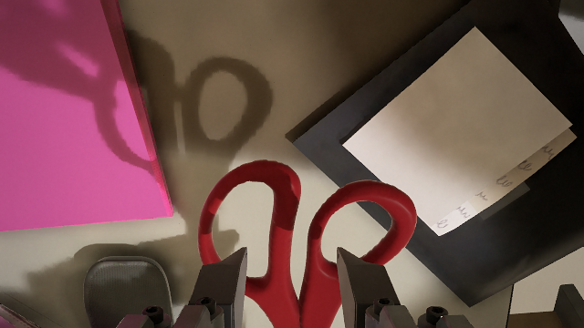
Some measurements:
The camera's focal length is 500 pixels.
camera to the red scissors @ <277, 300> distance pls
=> About 22.2 centimetres
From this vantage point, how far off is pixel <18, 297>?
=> About 34.2 centimetres
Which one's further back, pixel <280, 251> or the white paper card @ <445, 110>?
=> The white paper card @ <445, 110>
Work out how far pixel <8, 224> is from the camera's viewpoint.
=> About 30.0 centimetres
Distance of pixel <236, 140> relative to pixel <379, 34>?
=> About 9.5 centimetres
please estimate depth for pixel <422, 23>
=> About 24.0 centimetres
